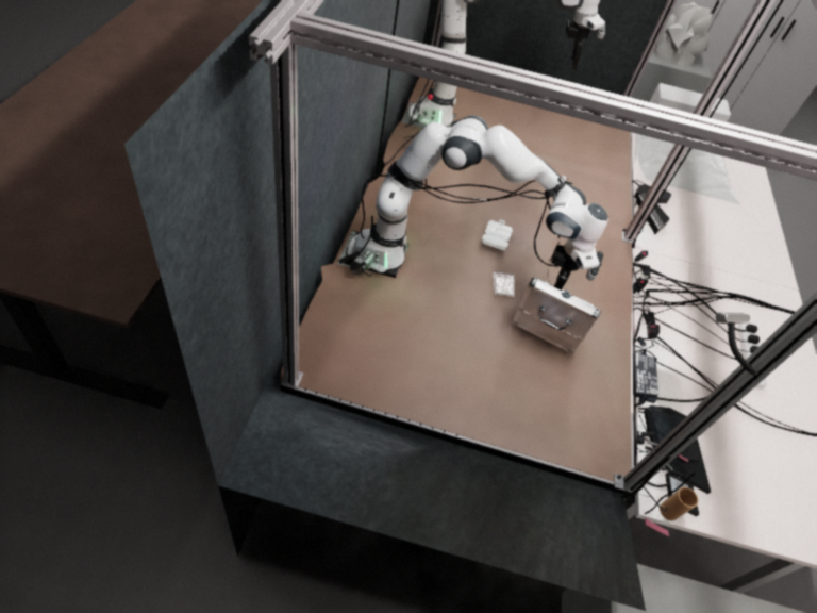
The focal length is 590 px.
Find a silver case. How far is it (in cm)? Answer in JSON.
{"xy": [542, 310], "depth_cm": 199.2}
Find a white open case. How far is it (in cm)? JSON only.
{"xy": [497, 232], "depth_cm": 248.0}
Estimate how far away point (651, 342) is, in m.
2.257
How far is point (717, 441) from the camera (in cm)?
202.1
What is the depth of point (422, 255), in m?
2.359
